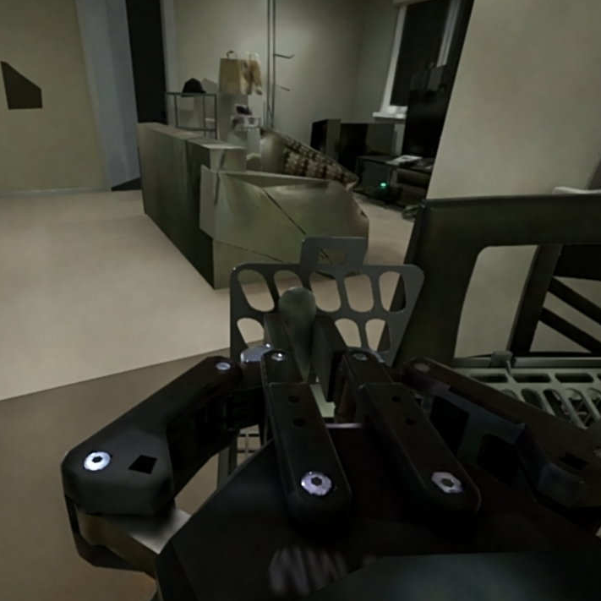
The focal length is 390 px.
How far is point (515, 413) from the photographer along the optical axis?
0.362ft

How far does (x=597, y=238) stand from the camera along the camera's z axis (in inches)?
8.48

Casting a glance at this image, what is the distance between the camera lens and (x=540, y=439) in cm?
10.1

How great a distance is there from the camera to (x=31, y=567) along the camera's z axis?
828 millimetres

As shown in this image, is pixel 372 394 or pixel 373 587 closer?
pixel 373 587

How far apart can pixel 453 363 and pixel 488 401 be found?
12.4 centimetres

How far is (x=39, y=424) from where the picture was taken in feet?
3.992

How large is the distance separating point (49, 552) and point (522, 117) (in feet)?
4.914

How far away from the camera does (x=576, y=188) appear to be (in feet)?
2.869

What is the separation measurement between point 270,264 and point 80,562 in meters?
1.094

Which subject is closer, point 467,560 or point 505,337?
point 467,560

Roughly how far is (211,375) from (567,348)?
1.011 m

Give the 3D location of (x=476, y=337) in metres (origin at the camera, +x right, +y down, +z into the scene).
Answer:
(0.446, 0.113, 1.111)

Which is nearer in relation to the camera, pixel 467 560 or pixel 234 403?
pixel 467 560

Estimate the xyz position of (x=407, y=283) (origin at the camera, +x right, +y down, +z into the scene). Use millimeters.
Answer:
(45, -5, 188)

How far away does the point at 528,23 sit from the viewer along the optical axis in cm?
90.6

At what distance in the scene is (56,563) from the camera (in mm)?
846
